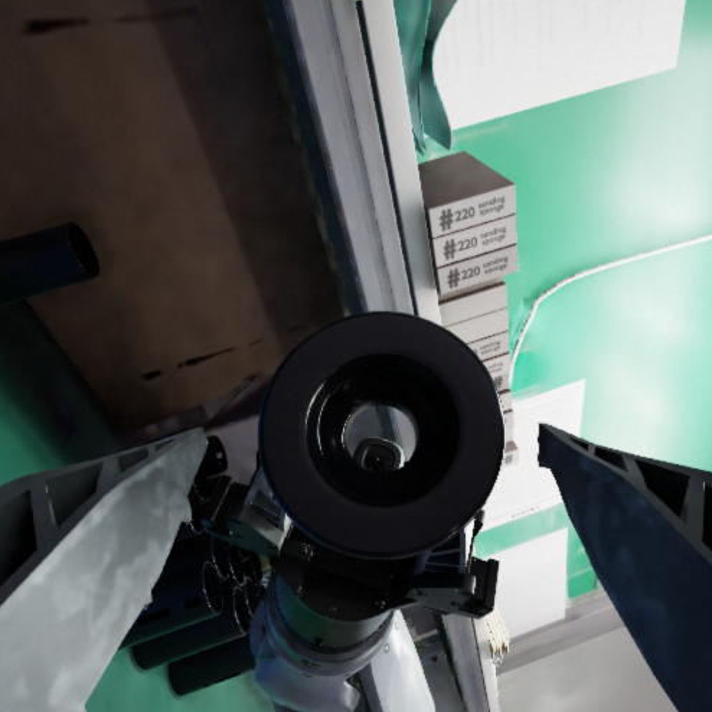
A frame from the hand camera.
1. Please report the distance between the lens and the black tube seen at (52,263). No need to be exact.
47 centimetres.
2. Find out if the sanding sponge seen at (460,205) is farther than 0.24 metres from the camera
Yes.
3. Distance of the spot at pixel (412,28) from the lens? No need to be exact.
40 centimetres.
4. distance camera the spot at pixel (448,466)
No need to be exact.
11 centimetres.
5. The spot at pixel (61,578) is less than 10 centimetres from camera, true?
Yes.
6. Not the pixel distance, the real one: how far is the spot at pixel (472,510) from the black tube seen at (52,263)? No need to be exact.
47 centimetres.
